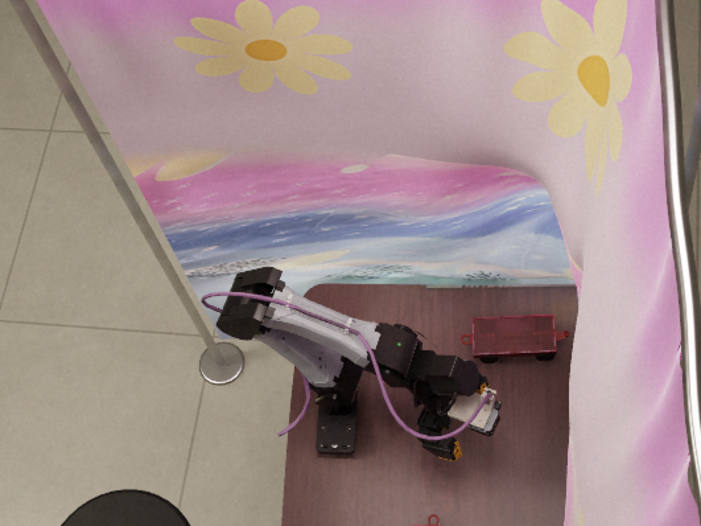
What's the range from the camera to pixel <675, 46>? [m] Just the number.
1.27

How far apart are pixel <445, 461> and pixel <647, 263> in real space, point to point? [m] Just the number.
0.89

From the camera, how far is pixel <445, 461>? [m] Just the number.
2.25

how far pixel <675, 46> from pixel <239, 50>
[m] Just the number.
0.75

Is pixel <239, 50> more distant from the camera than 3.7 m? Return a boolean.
false

